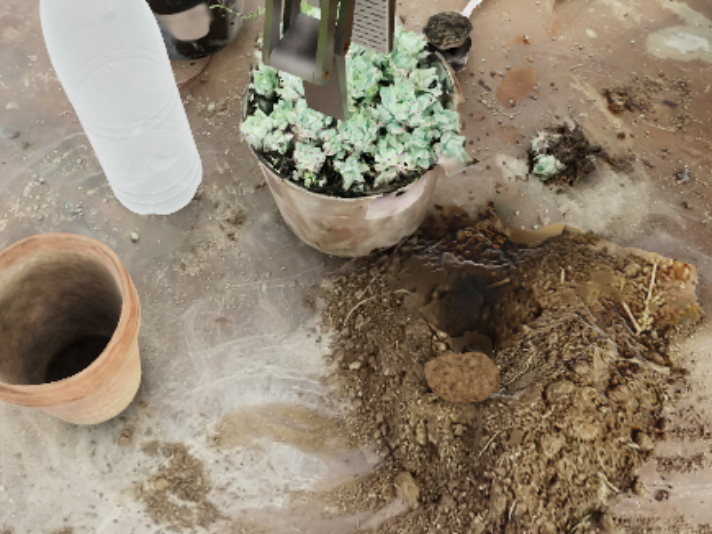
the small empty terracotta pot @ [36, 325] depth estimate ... 0.651 m.
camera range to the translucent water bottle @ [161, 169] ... 0.686 m.
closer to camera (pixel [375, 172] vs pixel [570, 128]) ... Pixel [375, 172].
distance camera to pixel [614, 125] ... 0.772 m.
